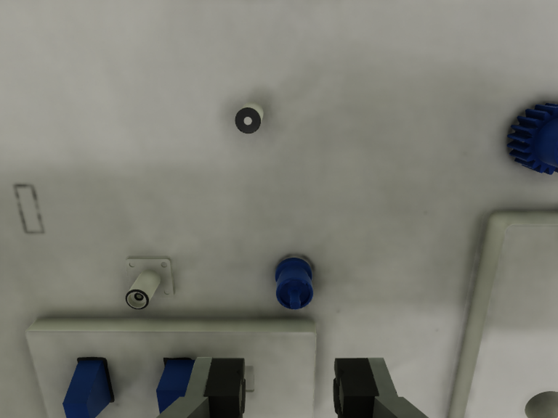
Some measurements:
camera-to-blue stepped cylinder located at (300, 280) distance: 5.5 inches
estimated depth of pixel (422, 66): 5.1 inches
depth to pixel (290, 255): 6.0 inches
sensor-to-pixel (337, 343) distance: 6.6 inches
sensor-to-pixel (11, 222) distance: 5.9 inches
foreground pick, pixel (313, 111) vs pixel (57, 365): Pixel (313, 111)
